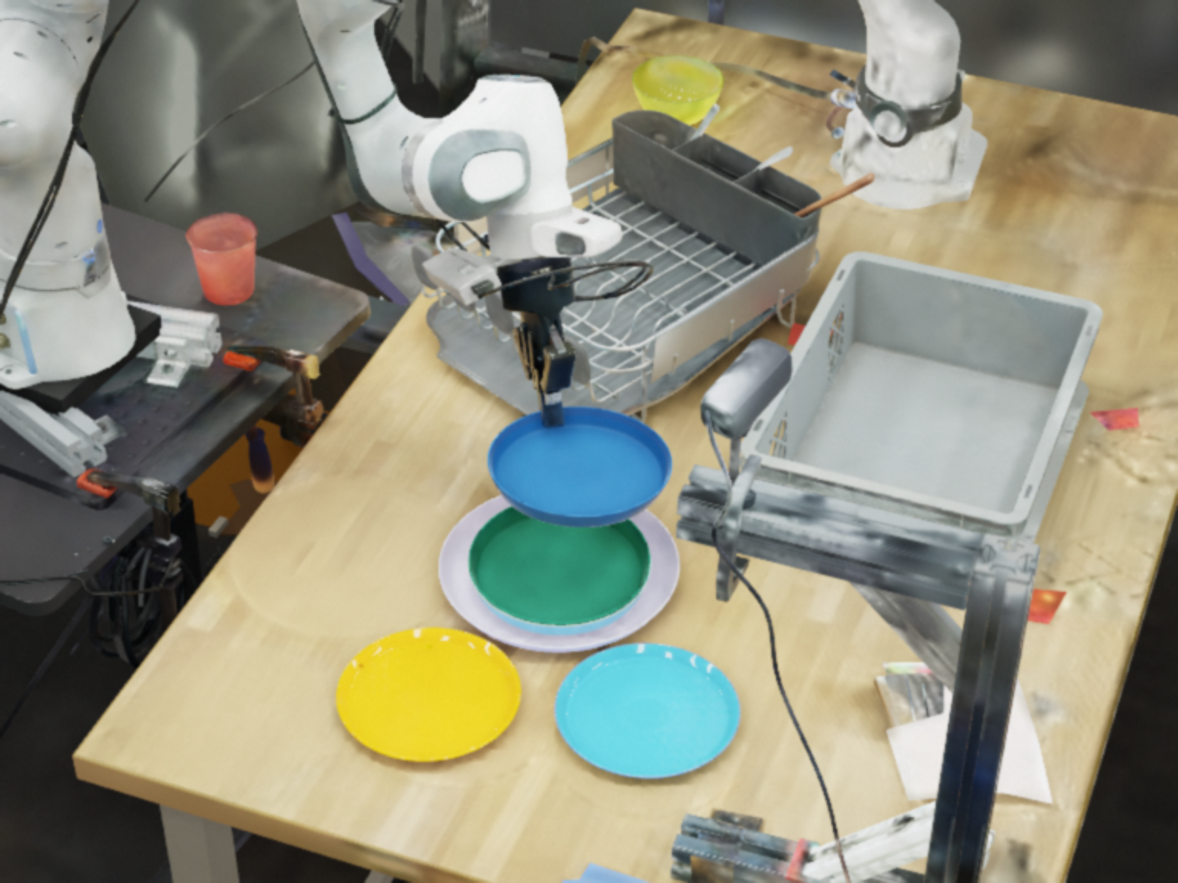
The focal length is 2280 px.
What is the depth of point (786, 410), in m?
2.400
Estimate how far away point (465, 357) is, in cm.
259.2
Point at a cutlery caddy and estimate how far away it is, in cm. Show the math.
Location: (666, 155)
Edges: (688, 225), (729, 145)
Size in pixels = sqrt((729 - 688)**2 + (225 - 145)**2) = 90 px
True size ~ 10.5 cm
Distance from the camera = focal length * true size / size in pixels = 2280 * 10.5 / 90 = 266.0 cm
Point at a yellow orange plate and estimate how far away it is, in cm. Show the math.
Location: (427, 675)
Edges: (336, 694), (521, 694)
Size in pixels = 521 - 336 = 185 px
True size ~ 17.8 cm
Distance from the camera = focal length * true size / size in pixels = 2280 * 17.8 / 185 = 219.4 cm
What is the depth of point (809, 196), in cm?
262.7
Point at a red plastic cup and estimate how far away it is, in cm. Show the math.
Location: (224, 259)
Edges: (221, 213), (221, 305)
Size in pixels = 305 - 213 = 92 px
True size ~ 10.5 cm
Distance from the camera = focal length * true size / size in pixels = 2280 * 10.5 / 92 = 260.2 cm
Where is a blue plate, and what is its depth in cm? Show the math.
Location: (586, 483)
Edges: (487, 466), (671, 466)
Size in pixels = 671 - 487 = 184 px
True size ~ 18.3 cm
Distance from the camera = focal length * true size / size in pixels = 2280 * 18.3 / 184 = 226.8 cm
